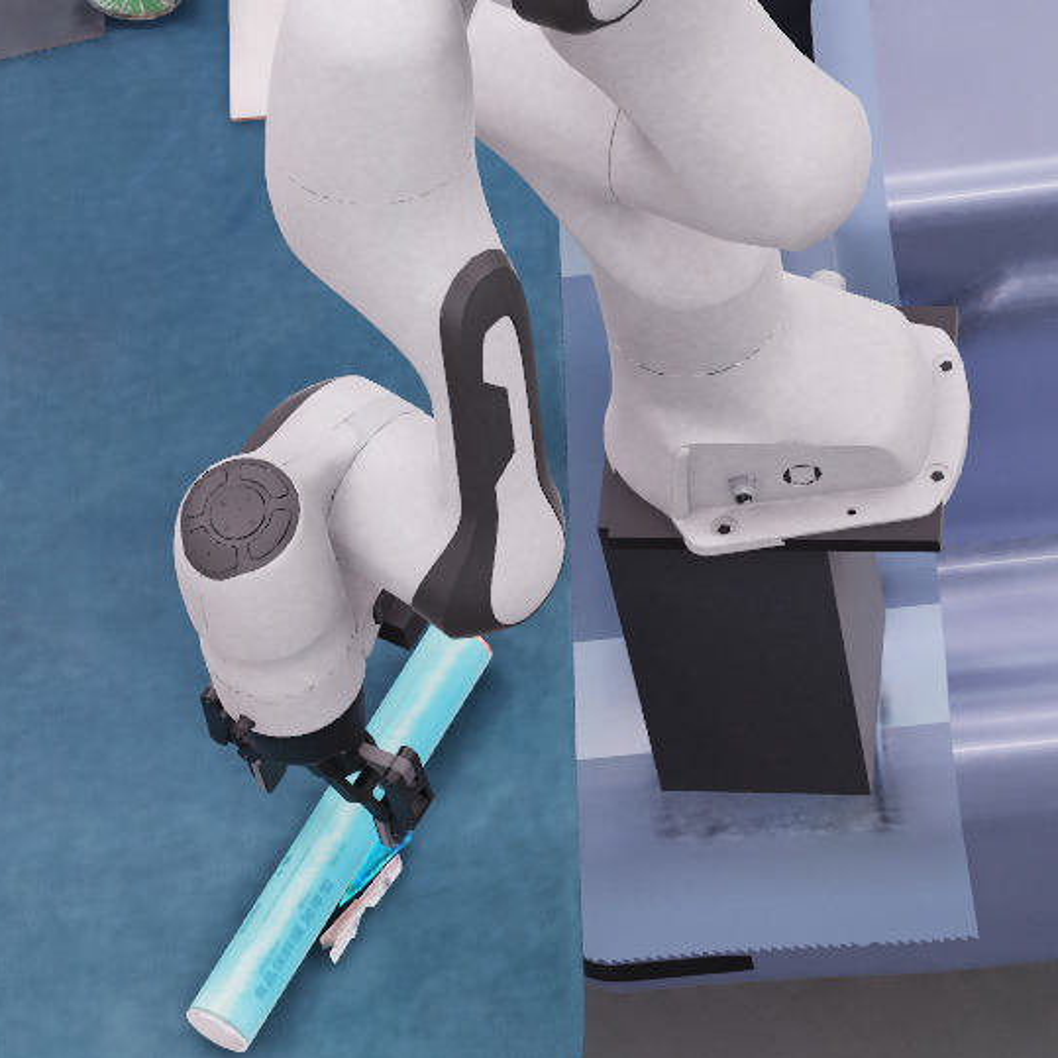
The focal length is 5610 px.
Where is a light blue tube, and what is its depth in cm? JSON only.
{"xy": [240, 972], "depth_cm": 332.4}
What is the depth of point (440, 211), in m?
2.951
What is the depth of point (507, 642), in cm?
344.5
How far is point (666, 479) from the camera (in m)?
3.419
